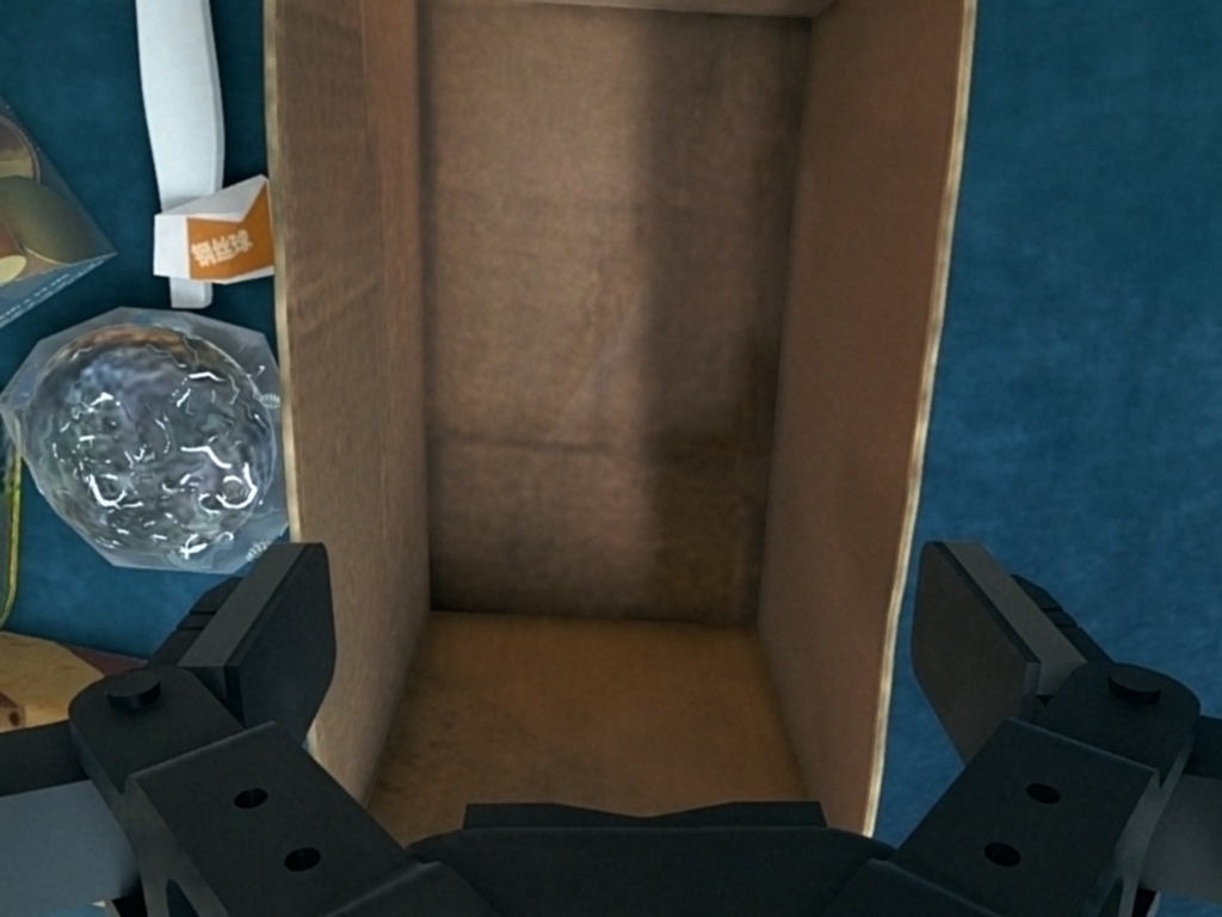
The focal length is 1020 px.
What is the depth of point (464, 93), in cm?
33.6
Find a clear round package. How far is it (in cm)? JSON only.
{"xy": [189, 451], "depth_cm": 32.7}
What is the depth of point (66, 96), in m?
0.338
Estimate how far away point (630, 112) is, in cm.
33.8
